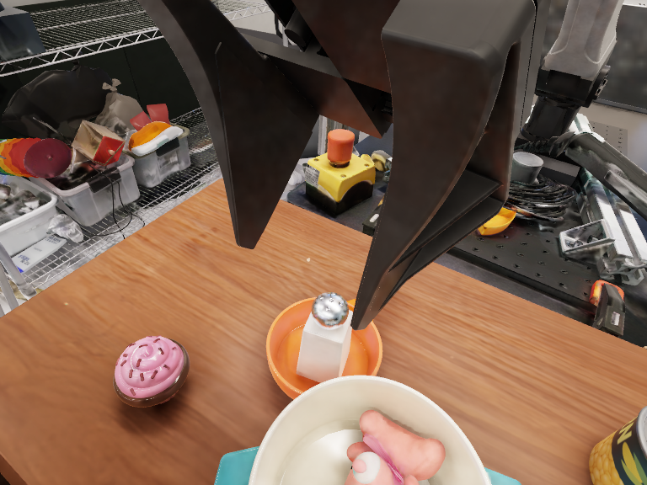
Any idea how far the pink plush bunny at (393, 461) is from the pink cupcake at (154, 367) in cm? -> The pink plush bunny at (393, 461) and the pink cupcake at (154, 367) sit about 16.5 centimetres from each other.
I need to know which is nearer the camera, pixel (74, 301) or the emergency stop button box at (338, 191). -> Out of pixel (74, 301) and the emergency stop button box at (338, 191), closest to the camera is pixel (74, 301).
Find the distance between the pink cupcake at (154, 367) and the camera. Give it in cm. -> The pink cupcake at (154, 367) appears at a camera distance of 23.9 centimetres.
